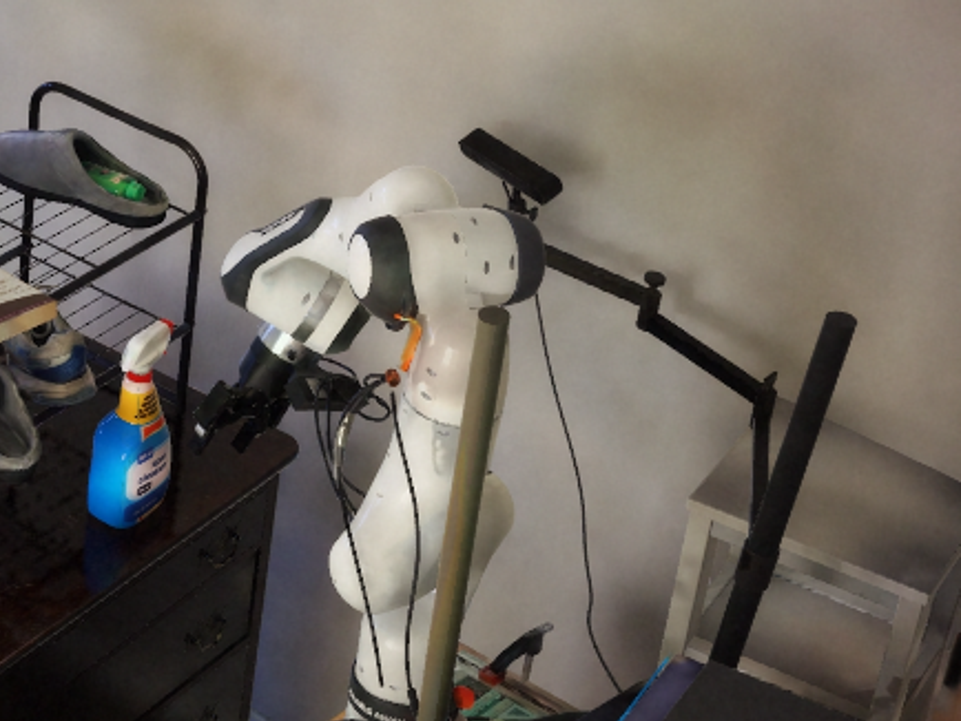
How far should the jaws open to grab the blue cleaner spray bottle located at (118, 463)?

0.10 m wide.

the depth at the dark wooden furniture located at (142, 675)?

That's 3.96 m.

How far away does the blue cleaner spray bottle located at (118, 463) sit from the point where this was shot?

The depth is 3.78 m.

